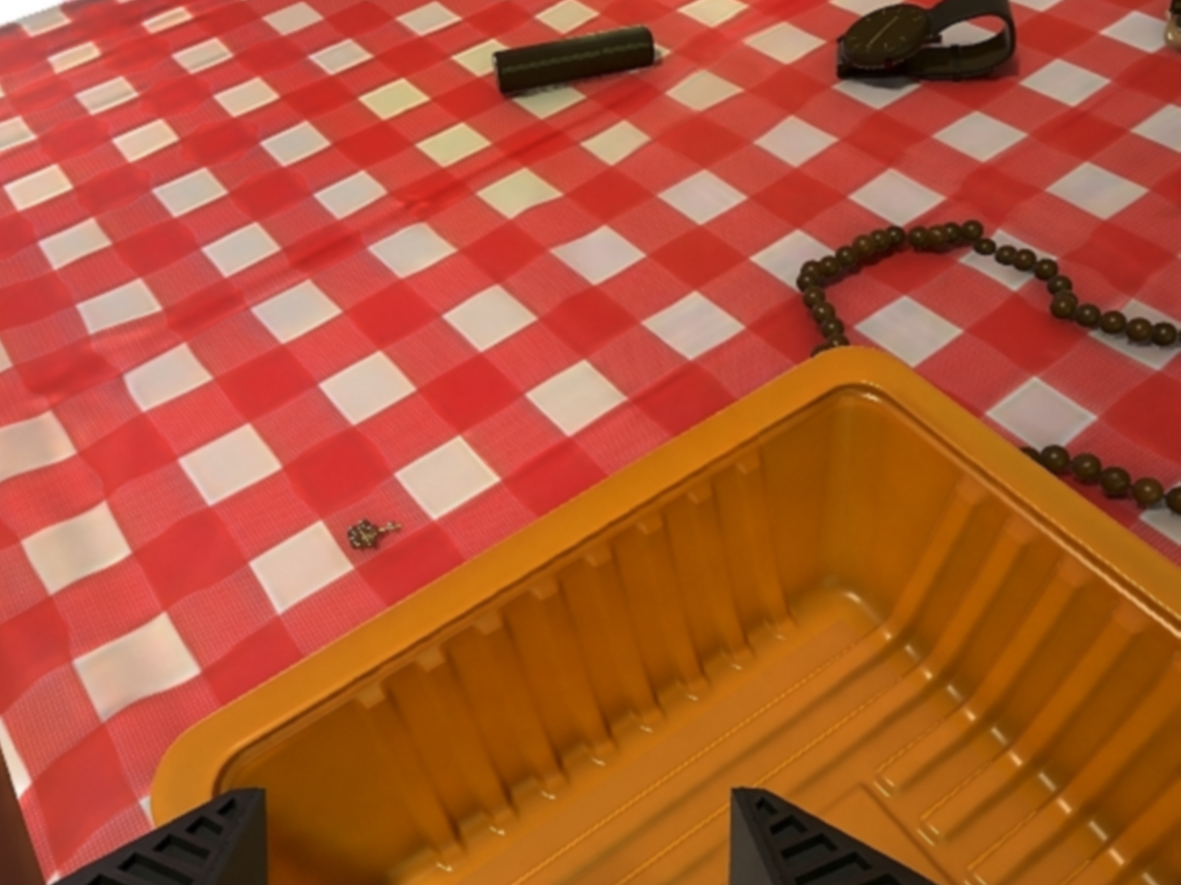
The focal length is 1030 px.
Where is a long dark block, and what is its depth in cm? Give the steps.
Pixel: (624, 44)
Opposite edges: (601, 54), (654, 44)
Span in pixels = sqrt((654 - 601)^2 + (54 - 44)^2) = 54 px
True span: about 2.5 cm
Depth = focal length * true span / span in pixels = 1030 * 2.5 / 54 = 47.7 cm
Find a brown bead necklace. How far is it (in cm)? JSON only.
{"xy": [1110, 324], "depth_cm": 33.3}
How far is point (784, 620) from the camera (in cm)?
27.9
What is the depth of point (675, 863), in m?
0.24
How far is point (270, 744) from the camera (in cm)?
21.3
